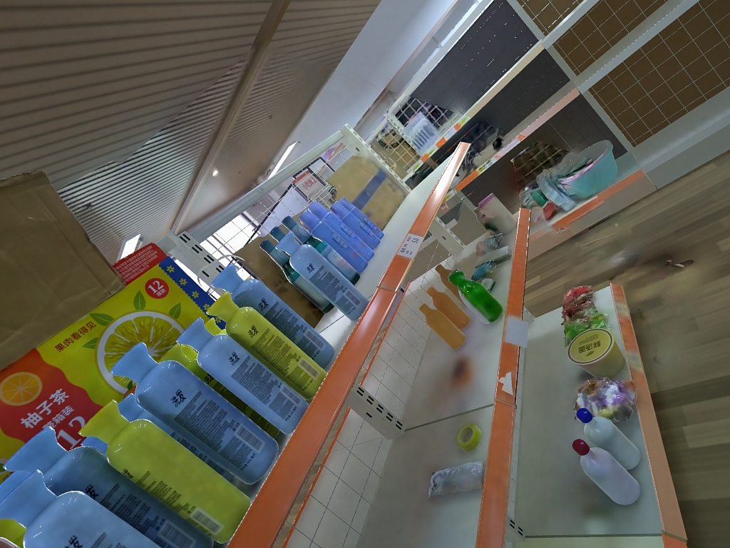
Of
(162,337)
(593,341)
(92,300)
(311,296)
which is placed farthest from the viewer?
(593,341)

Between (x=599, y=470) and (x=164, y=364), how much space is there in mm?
943

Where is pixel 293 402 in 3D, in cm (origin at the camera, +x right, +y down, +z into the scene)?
(-9.4, 16.8, 48.9)

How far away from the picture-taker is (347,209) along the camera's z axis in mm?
1159

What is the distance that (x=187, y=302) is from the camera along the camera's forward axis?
0.748 metres

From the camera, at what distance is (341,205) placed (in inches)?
44.21

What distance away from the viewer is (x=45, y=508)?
31.7 cm

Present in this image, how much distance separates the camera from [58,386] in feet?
1.831

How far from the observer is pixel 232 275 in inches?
22.10

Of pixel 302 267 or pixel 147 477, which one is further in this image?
pixel 302 267

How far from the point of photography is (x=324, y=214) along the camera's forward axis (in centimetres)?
101.9

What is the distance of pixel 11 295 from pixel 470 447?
79.0 cm

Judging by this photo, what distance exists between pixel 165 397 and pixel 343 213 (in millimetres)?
777

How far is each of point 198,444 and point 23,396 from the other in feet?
0.998

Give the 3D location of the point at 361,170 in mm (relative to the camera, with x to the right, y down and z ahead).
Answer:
(-12, -395, 1429)

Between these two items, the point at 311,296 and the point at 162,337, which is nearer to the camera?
the point at 162,337

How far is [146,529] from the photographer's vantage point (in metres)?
0.373
